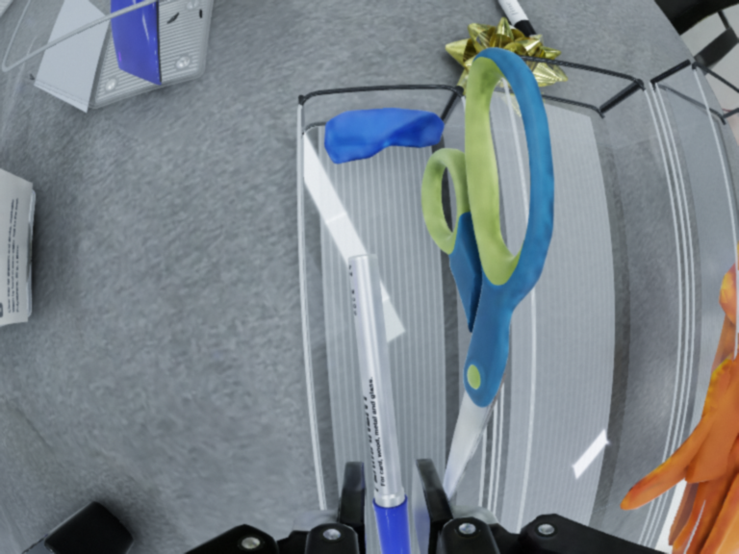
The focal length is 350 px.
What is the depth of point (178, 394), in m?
0.157
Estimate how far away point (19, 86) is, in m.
0.143
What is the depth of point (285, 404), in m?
0.163
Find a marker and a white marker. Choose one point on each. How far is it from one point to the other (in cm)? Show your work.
Marker: at (381, 416), depth ≈ 14.2 cm
White marker: at (516, 11), depth ≈ 16.9 cm
Offset in the image plane ≈ 24.9 cm
Depth offset = 16.9 - 14.2 = 2.7 cm
Straight-line distance = √(offset in the image plane² + depth offset²) = √(24.9² + 2.7²) = 25.0 cm
